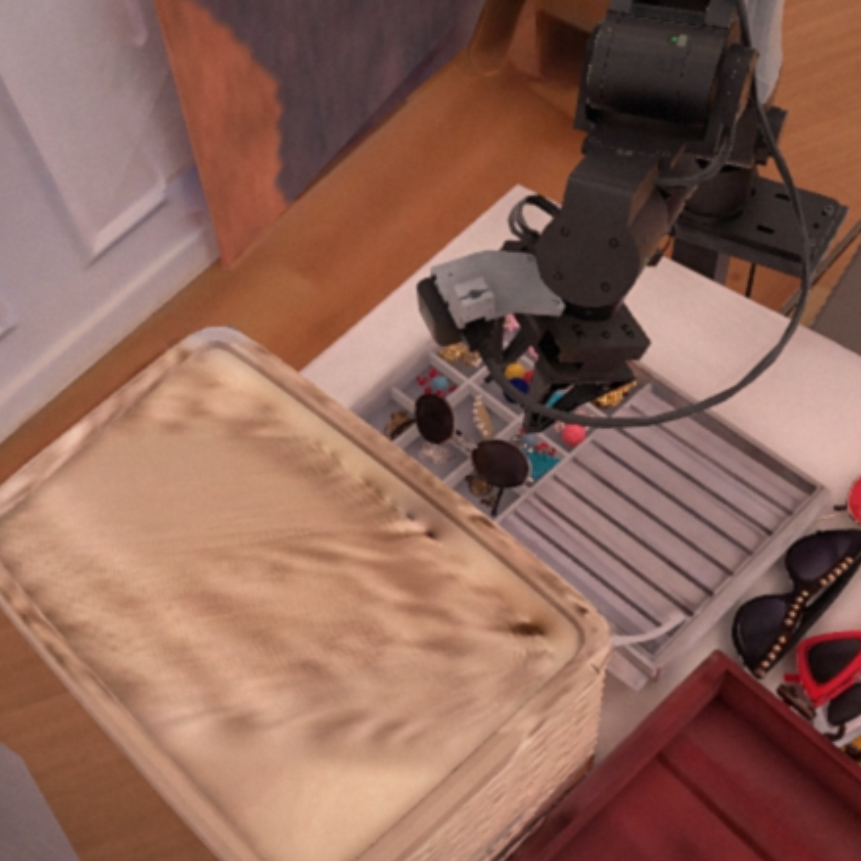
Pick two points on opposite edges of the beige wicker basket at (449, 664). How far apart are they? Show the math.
Real size ≈ 37.3 cm
Edges: (100, 405), (508, 843)
Size in pixels = √((508 − 100)² + (843 − 405)²) = 599 px
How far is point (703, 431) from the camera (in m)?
0.876
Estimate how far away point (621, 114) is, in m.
0.651
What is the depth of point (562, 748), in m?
0.677
